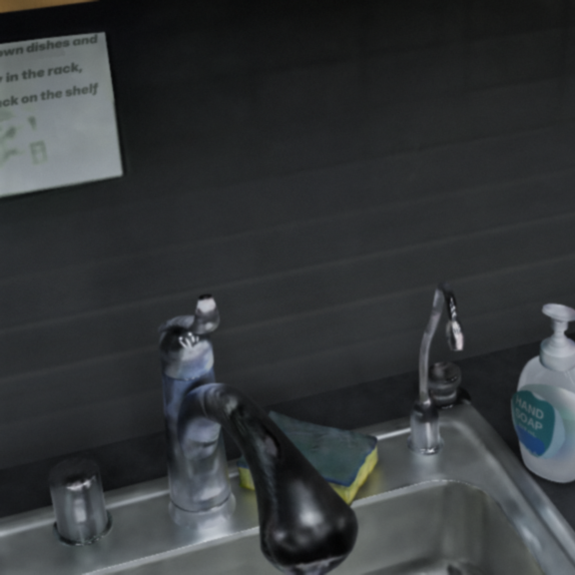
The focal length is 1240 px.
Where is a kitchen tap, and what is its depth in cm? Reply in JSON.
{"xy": [190, 357], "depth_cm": 96.2}
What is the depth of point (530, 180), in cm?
117.9
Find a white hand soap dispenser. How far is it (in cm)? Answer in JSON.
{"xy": [544, 396], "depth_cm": 104.7}
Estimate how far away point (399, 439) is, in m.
1.14
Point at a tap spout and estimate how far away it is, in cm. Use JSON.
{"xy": [301, 529], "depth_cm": 76.3}
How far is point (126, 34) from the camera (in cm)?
96.5
